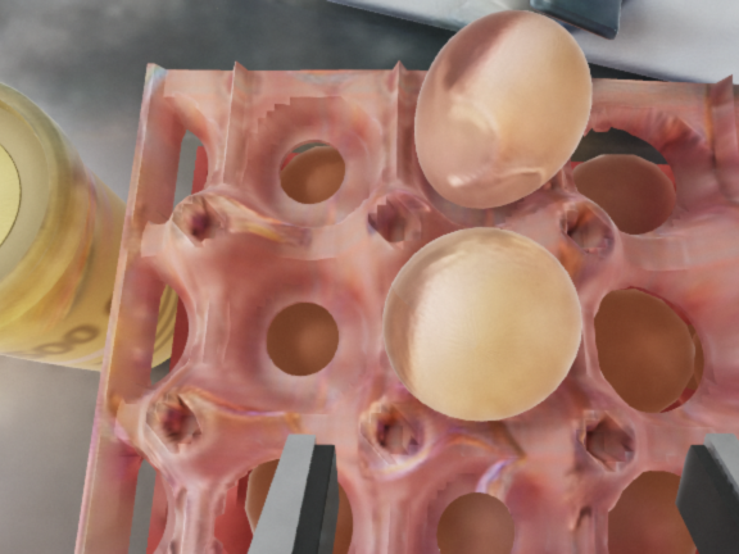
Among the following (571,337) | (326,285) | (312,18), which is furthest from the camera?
(312,18)

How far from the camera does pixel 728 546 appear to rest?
7.7 centimetres

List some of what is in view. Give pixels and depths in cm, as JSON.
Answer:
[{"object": "brown egg", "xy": [529, 94], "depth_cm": 13.2}]

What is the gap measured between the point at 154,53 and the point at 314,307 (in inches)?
8.85

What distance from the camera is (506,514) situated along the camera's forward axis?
16.4 cm

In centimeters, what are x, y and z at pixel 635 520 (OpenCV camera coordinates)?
(7.1, 6.5, 16.1)

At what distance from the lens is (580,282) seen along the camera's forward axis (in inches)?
5.85

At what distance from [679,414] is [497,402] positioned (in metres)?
0.064

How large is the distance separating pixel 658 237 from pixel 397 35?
8.49 inches

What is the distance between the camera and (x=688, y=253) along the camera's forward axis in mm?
157

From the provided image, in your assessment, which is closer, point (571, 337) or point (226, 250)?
point (571, 337)

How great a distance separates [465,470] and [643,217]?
93mm

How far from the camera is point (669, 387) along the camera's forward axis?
17.3cm

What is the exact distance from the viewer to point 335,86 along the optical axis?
0.178 meters

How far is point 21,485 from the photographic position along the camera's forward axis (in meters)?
0.289

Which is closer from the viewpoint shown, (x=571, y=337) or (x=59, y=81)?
(x=571, y=337)

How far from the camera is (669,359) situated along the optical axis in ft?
0.560

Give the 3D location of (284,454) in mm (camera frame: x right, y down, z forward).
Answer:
(-12, 25, 89)
